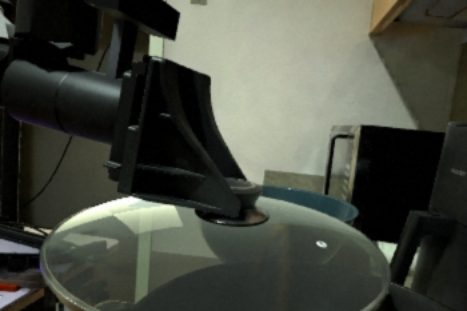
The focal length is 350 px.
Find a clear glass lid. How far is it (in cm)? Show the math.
Location: (187, 254)
Endpoints: (40, 266), (389, 266)
Apparent size = 389 − 40 = 349 px
Real size ≈ 23.6 cm
Distance from the camera = focal length × real size / apparent size = 350 × 23.6 / 349 = 23.7 cm
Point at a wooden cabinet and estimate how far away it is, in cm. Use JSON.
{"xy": [384, 7], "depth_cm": 96.2}
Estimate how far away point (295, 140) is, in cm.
120.4
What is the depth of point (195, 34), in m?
1.163
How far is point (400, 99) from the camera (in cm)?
117.9
